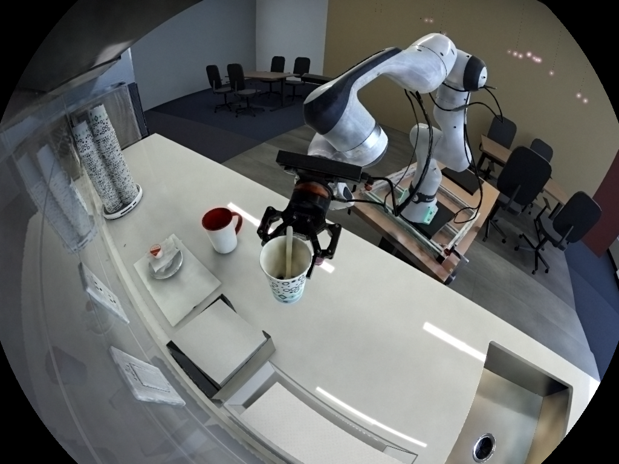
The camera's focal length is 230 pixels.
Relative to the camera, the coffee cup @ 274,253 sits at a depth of 39.3cm.
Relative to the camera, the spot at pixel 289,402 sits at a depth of 24.6cm.
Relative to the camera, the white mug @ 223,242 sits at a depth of 59.5cm.
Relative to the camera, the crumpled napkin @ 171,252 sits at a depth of 55.1cm.
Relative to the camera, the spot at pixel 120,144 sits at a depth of 117.0cm.
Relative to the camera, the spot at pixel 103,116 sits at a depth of 48.7cm.
